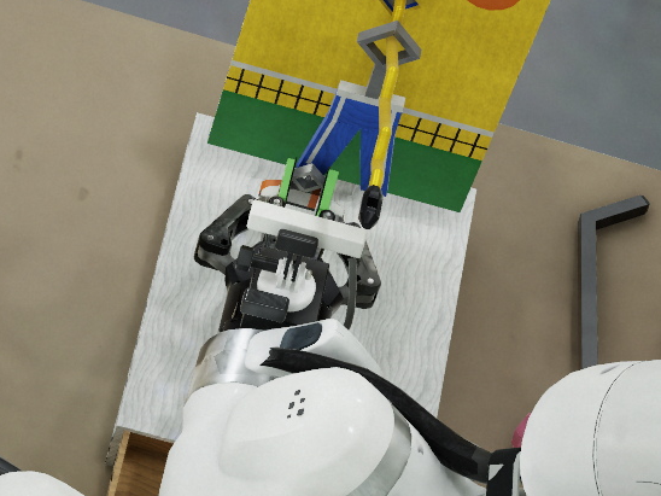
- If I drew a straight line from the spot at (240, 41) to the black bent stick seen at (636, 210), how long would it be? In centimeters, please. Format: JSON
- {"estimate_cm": 41}
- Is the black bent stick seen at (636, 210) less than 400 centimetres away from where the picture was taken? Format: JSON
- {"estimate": true}
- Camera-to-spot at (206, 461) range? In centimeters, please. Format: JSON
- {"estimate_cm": 190}
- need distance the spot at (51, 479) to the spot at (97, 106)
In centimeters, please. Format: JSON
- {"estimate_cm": 56}
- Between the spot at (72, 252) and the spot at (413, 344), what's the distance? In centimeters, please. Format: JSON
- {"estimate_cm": 27}
